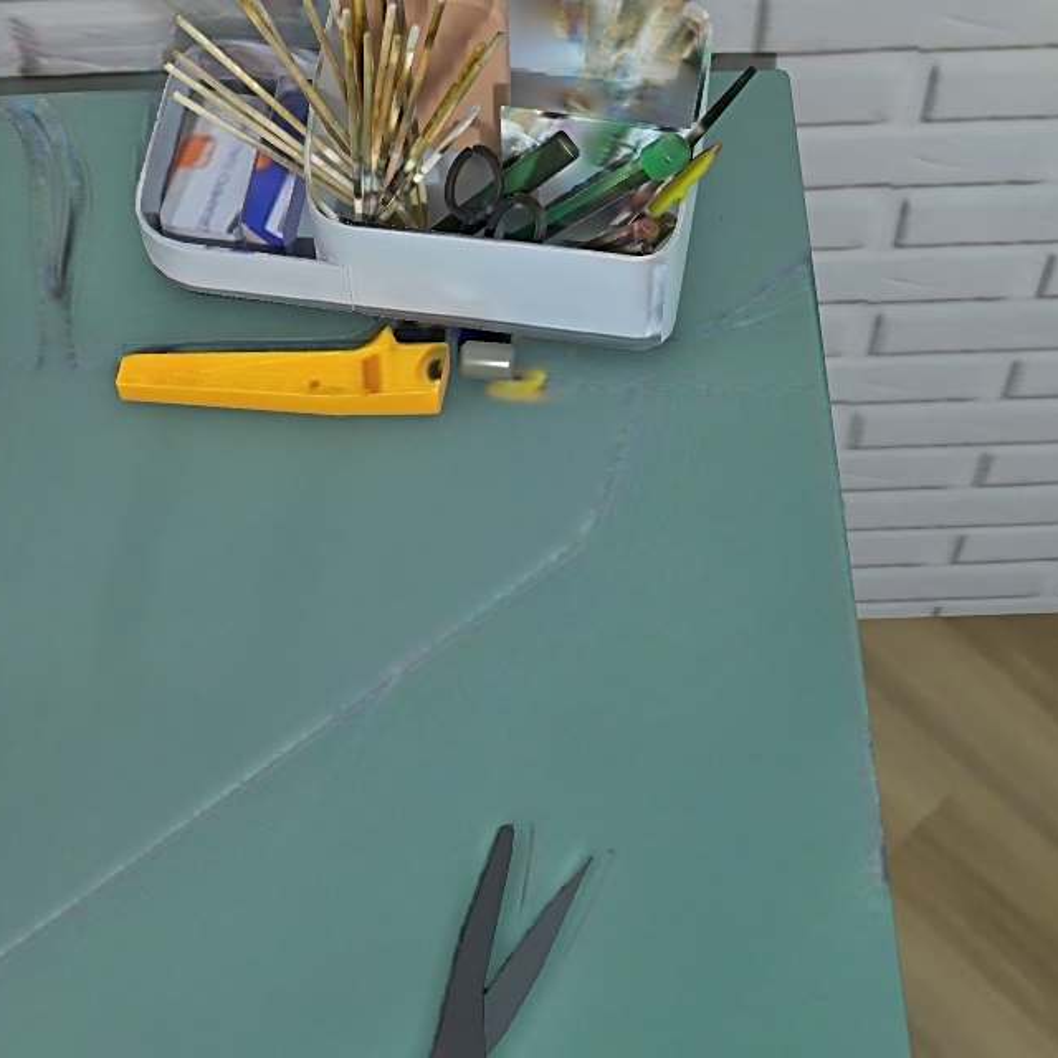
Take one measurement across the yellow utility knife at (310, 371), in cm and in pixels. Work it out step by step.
Real span ≈ 14.7 cm
Endpoints: (119, 371), (449, 371)
Span in the image = 449 − 119 = 330 px
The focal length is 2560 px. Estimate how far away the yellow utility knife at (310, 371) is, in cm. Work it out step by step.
Depth = focal length × real span ÷ span in the image = 2560 × 14.7 ÷ 330 = 114.0 cm
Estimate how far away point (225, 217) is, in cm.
113.0
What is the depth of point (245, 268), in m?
1.13
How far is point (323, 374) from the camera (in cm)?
112.8
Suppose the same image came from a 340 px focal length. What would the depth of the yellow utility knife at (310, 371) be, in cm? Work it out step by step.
Depth = focal length × real span ÷ span in the image = 340 × 14.7 ÷ 330 = 15.1 cm
